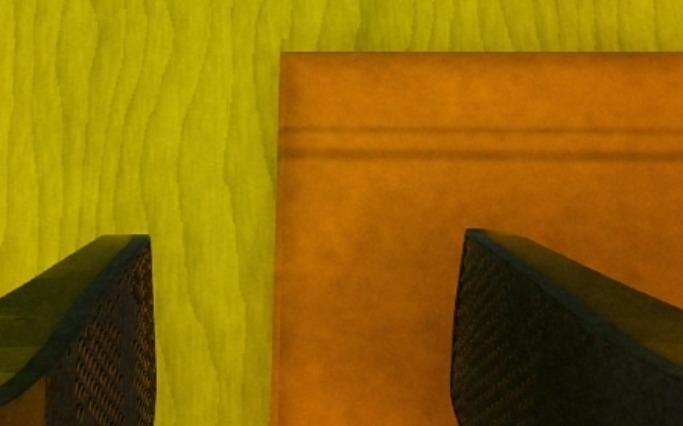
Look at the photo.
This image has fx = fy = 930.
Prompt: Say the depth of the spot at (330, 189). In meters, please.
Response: 0.145 meters

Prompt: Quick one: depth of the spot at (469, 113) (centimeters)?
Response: 15.0 centimeters

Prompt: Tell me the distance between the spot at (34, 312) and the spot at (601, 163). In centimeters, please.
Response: 9.7 centimeters

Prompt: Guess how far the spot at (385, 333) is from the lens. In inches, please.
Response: 5.5 inches

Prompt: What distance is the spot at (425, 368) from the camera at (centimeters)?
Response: 13.7 centimeters

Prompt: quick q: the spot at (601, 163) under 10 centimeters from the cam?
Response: Nope

